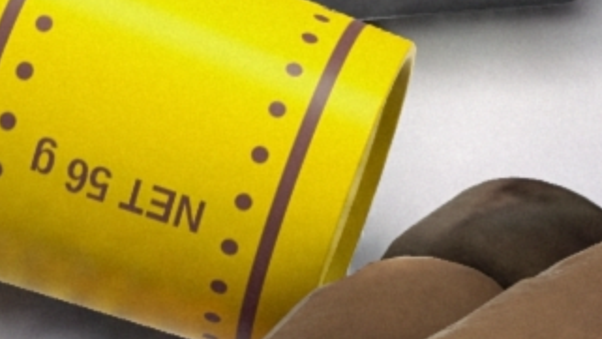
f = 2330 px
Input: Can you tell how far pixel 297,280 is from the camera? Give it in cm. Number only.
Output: 23.2
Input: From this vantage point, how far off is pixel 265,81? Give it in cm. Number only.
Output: 23.3
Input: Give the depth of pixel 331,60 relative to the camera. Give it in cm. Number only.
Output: 23.6
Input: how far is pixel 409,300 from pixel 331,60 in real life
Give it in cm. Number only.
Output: 3.1
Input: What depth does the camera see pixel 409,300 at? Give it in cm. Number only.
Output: 21.7
